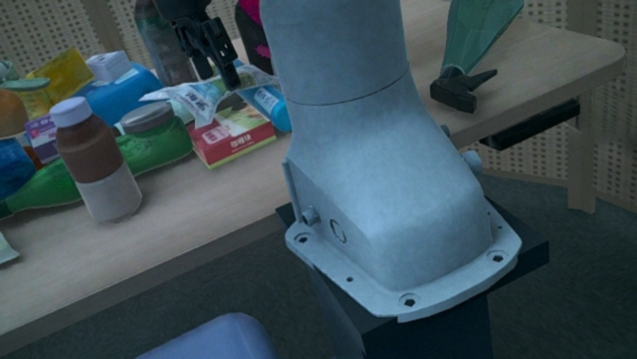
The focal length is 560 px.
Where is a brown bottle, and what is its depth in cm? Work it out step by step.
Position in the image: (90, 138)
Edges: (76, 124), (123, 218)
Apparent size = √((123 − 76)² + (218 − 124)²) = 105 px
Real size ≈ 12.3 cm
Depth = focal length × real size ÷ apparent size = 560 × 12.3 ÷ 105 = 65.6 cm
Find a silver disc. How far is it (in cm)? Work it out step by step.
Position in the image: (157, 112)
Edges: (122, 127), (172, 107)
Apparent size = √((172 − 122)² + (127 − 107)²) = 54 px
Real size ≈ 6.9 cm
Depth = focal length × real size ÷ apparent size = 560 × 6.9 ÷ 54 = 71.6 cm
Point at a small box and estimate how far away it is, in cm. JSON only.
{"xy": [103, 71], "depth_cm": 86.7}
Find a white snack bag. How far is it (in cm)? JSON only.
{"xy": [205, 93], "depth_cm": 77.8}
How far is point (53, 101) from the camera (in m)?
0.810
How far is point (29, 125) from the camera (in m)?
0.744
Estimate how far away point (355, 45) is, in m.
0.408
